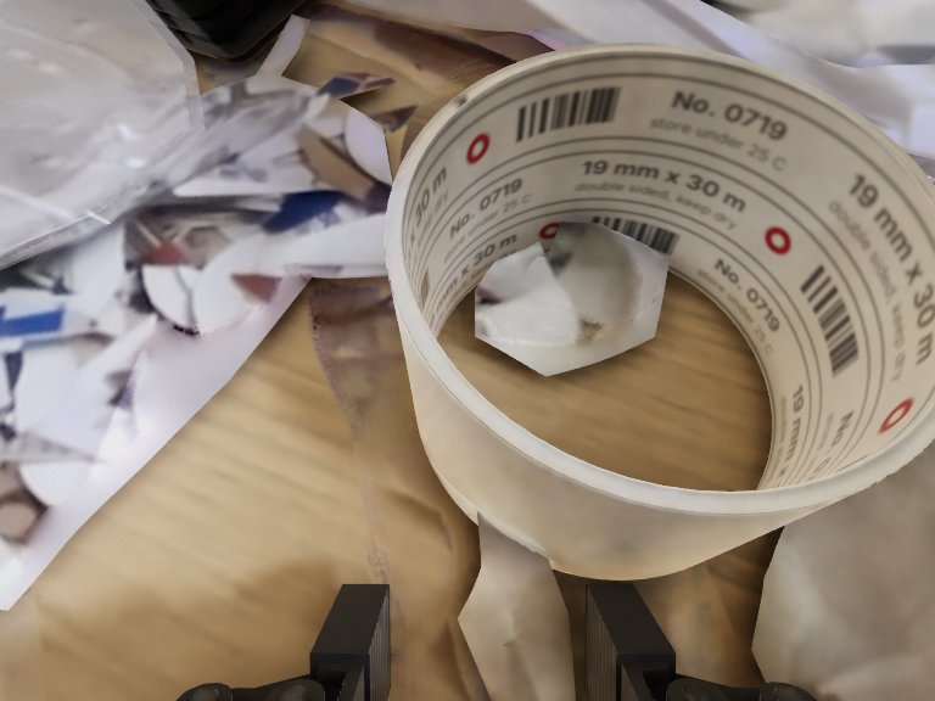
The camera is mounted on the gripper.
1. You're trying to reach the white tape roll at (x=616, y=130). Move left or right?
right
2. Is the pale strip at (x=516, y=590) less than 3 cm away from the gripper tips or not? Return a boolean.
true
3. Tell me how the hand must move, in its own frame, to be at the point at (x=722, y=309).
6.2 cm to the right, 5.5 cm up and 5.5 cm forward
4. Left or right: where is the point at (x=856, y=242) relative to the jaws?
right
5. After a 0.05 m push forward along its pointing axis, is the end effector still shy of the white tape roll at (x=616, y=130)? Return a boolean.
false
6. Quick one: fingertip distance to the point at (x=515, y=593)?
about 1.1 cm
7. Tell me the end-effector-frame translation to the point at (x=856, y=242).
6.8 cm to the right, 6.7 cm up and 1.4 cm forward
